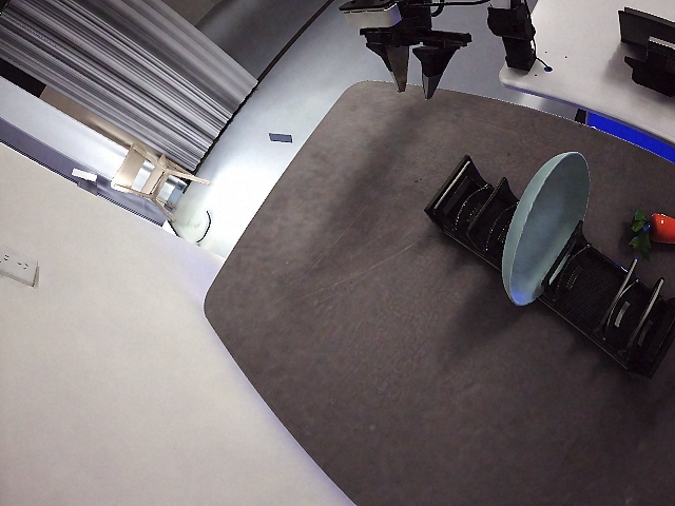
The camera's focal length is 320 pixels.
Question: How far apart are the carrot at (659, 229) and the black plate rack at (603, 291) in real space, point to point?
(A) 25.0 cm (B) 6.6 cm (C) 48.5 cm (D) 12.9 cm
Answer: D

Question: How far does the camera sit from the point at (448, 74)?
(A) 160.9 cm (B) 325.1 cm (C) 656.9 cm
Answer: A

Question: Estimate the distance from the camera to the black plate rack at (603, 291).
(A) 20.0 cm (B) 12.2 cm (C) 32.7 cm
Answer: C

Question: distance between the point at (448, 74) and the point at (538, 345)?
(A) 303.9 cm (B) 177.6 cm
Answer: B

